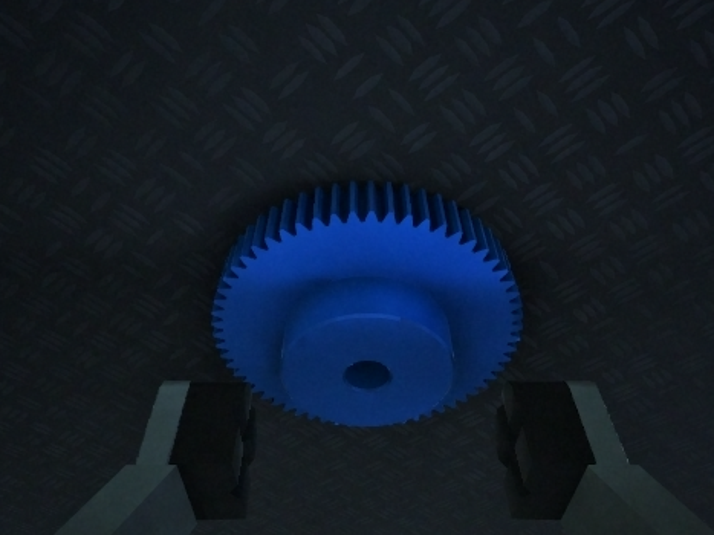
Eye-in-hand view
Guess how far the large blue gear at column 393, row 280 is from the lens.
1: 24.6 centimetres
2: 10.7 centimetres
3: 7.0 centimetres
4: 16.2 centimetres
2
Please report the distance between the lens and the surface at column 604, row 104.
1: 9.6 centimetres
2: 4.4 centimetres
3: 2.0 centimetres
1
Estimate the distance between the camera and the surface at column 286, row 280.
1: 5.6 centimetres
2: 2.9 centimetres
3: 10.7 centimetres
3
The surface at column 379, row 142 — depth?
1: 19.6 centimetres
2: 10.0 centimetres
2
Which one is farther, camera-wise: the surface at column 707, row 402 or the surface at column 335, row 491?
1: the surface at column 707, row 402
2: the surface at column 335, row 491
2
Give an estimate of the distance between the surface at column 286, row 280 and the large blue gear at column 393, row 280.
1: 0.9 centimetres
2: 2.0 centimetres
2
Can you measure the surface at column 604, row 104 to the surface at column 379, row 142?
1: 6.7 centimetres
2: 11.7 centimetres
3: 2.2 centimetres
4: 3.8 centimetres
4
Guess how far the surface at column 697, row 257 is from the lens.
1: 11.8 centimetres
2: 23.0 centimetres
1
